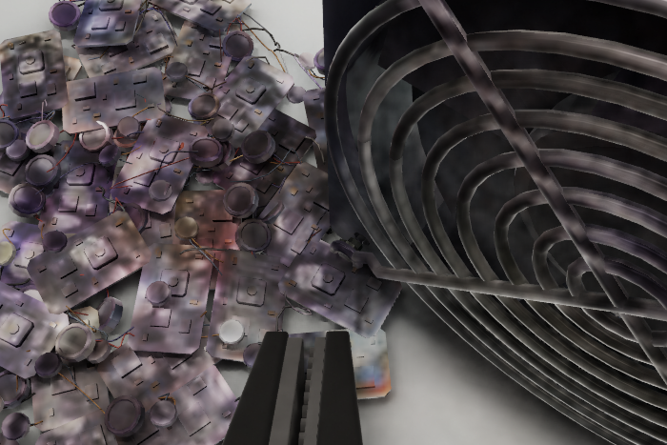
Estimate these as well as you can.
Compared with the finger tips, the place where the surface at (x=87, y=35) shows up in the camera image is higher.
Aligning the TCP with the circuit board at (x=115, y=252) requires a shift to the left.
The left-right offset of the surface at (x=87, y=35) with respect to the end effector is 5.9 centimeters to the left.
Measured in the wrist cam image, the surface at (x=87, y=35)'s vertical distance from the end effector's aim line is 6.0 centimeters up.
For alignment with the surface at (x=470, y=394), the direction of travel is right.
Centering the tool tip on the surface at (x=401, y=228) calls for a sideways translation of 1.9 centimeters to the right.
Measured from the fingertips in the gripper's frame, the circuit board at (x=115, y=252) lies 4.4 centimeters to the left, 1.8 centimeters up and 2.7 centimeters forward.
